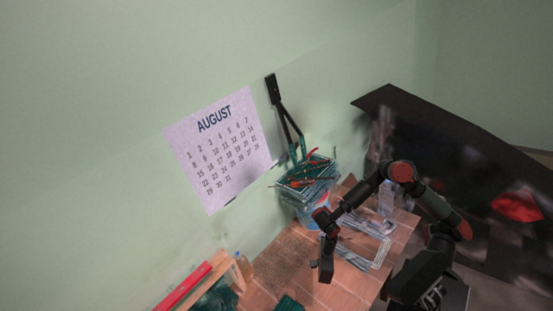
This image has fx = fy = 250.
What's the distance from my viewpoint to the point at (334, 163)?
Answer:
Approx. 49.8 inches.
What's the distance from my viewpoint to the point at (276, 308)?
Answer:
Approx. 36.9 inches.
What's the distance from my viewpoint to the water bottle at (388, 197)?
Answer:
Approx. 49.1 inches.
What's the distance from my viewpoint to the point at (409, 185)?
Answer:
Approx. 32.6 inches.
